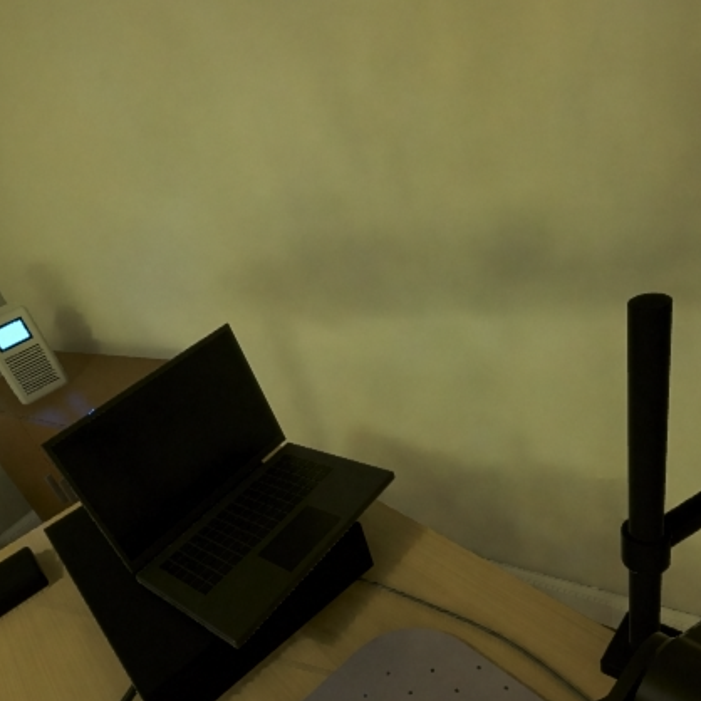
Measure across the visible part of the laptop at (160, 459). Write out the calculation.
Physical span ≈ 33.7 cm
Edge pixels: (85, 509), (263, 391)
Apparent span = √((263 - 85)² + (509 - 391)²) = 214 px
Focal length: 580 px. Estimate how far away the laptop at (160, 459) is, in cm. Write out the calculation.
Depth = focal length · physical span / apparent span = 580 · 33.7 / 214 = 91.3 cm
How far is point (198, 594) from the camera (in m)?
0.772
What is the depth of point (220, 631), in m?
0.710
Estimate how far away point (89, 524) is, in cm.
101.0
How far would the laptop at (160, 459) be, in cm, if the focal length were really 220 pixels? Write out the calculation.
Depth = focal length · physical span / apparent span = 220 · 33.7 / 214 = 34.6 cm
